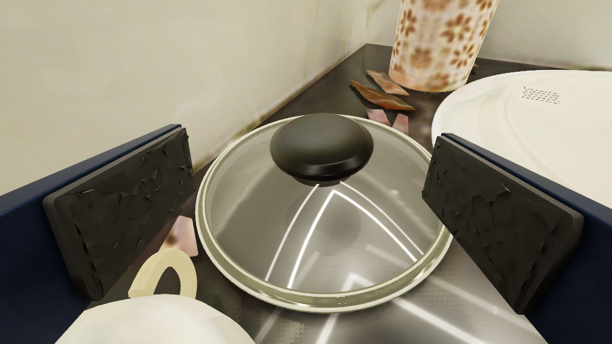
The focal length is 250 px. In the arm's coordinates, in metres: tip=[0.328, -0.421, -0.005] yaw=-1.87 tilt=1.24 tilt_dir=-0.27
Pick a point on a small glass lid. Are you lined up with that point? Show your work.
Small glass lid: pixel (304, 224)
Spot straight below the gripper: (313, 227)
Error right in the picture: about -0.005 m
Error up in the picture: about 0.002 m
Picture right, in the arm's axes = (cos(yaw), sin(yaw)) = (cos(-1.87), sin(-1.87)) = (-0.295, -0.956)
Picture up, in the arm's axes = (-sin(yaw), cos(yaw)) = (0.956, -0.295)
Move = error right * picture right + error up * picture up = -0.005 * (-0.295, -0.956) + 0.002 * (0.956, -0.295) = (0.003, 0.004) m
Target = tip + move = (0.328, -0.421) + (0.003, 0.004) = (0.331, -0.417) m
Length of the move = sqrt(0.003^2 + 0.004^2) = 0.005 m
Lined up (within 0.02 m)? 0.005 < 0.02, so yes
